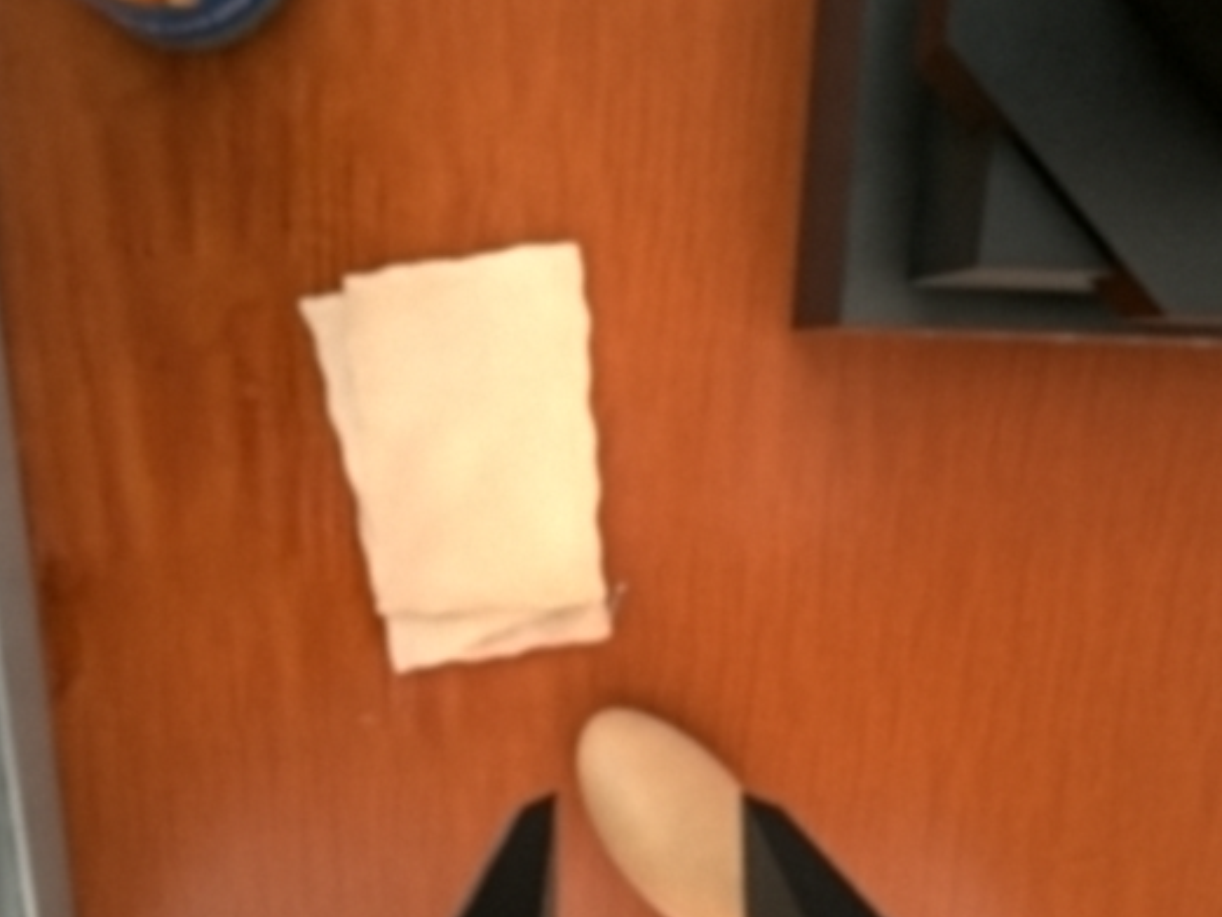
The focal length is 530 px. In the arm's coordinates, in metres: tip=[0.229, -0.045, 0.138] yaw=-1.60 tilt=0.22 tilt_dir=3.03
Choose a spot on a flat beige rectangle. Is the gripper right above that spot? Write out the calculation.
Flat beige rectangle: at (489, 535)
Where the gripper would land: (632, 675)
Offset right in the image ≈ -0.044 m
Offset up in the image ≈ 0.048 m
Image right, in the arm's axes = (cos(yaw), sin(yaw)) = (cos(-1.60), sin(-1.60)) = (-0.029, -1.000)
Image up, in the arm's axes = (-sin(yaw), cos(yaw)) = (1.000, -0.029)
Move = offset right × image right + offset up × image up = -0.044 × (-0.029, -1.000) + 0.048 × (1.000, -0.029) = (0.049, 0.043) m
Target = tip + move = (0.229, -0.045) + (0.049, 0.043) = (0.278, -0.002) m
Length of the move = √(0.049² + 0.043²) = 0.065 m
Lined up (within 0.02 m)? 0.065 ≥ 0.02, so no
